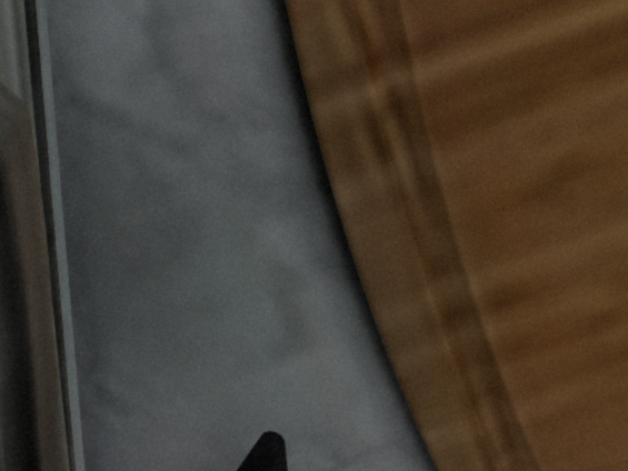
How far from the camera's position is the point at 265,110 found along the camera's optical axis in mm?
313

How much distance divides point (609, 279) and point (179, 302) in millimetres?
116

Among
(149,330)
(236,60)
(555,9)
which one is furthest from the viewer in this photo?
(149,330)

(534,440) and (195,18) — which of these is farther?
(534,440)

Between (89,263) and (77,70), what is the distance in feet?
0.179

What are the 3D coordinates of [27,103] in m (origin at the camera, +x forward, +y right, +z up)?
(0.244, -0.058, 0.027)

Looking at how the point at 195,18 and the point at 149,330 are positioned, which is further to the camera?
the point at 149,330

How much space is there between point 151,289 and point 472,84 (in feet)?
0.346

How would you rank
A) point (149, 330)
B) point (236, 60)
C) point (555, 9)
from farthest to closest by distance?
point (149, 330)
point (236, 60)
point (555, 9)

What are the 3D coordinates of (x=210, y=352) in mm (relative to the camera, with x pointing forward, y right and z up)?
(342, -29, -33)

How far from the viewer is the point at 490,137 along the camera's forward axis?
29.8 centimetres

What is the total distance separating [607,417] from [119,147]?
153mm

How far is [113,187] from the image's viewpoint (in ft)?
1.046

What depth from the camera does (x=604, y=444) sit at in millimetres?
341

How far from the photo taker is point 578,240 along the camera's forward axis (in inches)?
12.30

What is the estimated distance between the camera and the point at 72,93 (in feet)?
1.007

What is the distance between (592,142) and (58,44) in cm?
13.5

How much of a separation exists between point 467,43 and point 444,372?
0.299 ft

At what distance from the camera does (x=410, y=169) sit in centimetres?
30.3

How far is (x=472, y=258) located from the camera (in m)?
0.312

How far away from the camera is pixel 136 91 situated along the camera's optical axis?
30.8 centimetres

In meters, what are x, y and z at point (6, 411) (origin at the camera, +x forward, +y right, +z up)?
(0.108, -0.028, -0.016)
